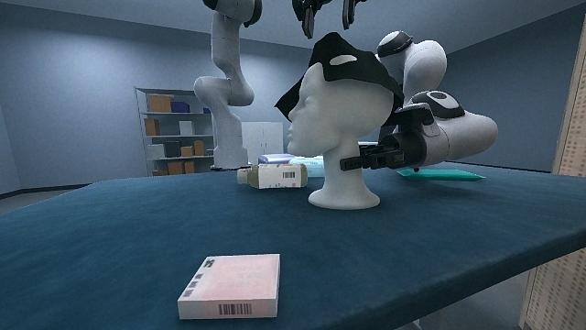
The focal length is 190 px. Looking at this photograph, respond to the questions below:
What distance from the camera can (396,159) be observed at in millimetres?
318

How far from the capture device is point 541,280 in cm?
74.9

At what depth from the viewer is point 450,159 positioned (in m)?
0.385

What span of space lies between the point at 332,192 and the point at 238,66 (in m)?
0.700

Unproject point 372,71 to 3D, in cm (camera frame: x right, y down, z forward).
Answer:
(12.8, -15.0, 29.9)

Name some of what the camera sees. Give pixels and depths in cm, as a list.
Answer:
- teal-green block (431, 172): 54.8 cm
- dark baseball cap (322, 52): 31.3 cm

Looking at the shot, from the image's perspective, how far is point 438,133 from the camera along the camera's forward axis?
13.83 inches

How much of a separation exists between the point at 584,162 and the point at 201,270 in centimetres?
114.9

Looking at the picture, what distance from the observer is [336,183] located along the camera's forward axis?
0.356 meters

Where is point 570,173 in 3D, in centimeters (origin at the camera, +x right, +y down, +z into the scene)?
(98.8, 3.1, 65.8)

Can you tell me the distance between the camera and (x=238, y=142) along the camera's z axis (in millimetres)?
827

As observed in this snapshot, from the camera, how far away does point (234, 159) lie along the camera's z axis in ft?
2.673

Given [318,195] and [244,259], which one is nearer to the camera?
[244,259]

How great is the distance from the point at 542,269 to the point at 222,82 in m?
1.505

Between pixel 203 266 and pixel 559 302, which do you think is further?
pixel 559 302

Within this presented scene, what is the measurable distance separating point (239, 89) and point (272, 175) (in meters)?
0.518

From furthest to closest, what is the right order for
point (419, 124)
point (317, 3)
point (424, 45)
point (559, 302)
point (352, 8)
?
point (559, 302), point (424, 45), point (419, 124), point (317, 3), point (352, 8)

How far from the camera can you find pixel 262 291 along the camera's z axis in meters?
0.143
